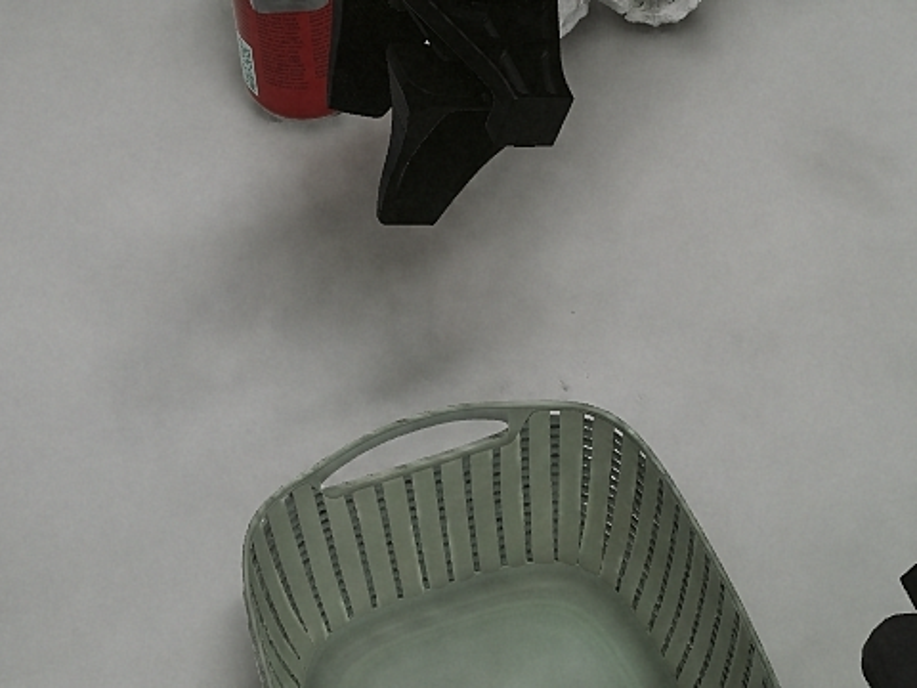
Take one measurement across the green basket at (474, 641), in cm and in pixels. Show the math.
Actual span ≈ 15.7 cm
Edge pixels: (244, 543), (710, 543)
Span in pixels = 710 - 244 = 466 px
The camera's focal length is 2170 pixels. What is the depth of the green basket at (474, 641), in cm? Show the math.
Depth = focal length × actual span / span in pixels = 2170 × 15.7 / 466 = 73.1 cm
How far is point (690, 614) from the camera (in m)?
0.751
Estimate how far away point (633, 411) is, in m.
0.858
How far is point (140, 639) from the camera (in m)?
0.819
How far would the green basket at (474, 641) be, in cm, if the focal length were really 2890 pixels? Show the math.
Depth = focal length × actual span / span in pixels = 2890 × 15.7 / 466 = 97.4 cm
